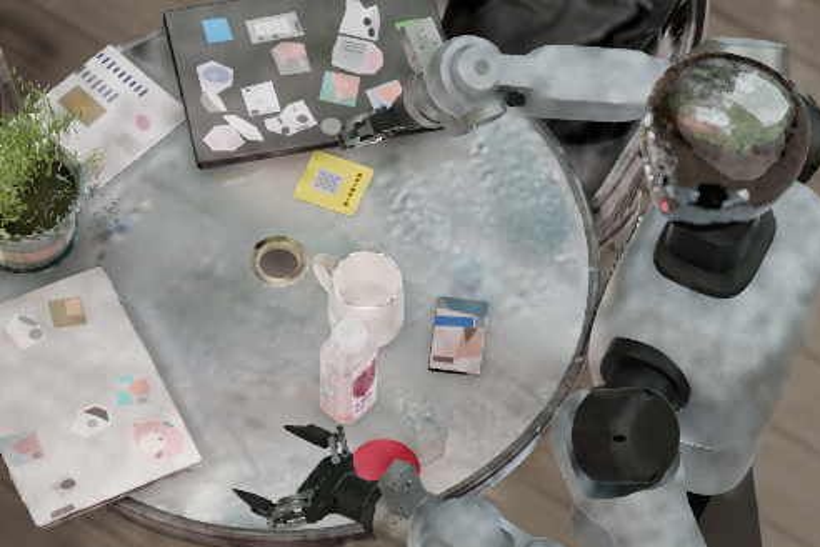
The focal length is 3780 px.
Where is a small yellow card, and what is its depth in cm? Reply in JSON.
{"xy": [324, 182], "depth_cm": 480.3}
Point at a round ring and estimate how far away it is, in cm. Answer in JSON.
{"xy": [282, 282], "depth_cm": 471.8}
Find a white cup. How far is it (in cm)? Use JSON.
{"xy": [364, 292], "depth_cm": 470.8}
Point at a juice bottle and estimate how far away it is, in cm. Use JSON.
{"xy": [340, 397], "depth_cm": 456.2}
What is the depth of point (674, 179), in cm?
384.6
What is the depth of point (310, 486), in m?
4.30
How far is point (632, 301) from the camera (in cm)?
398.6
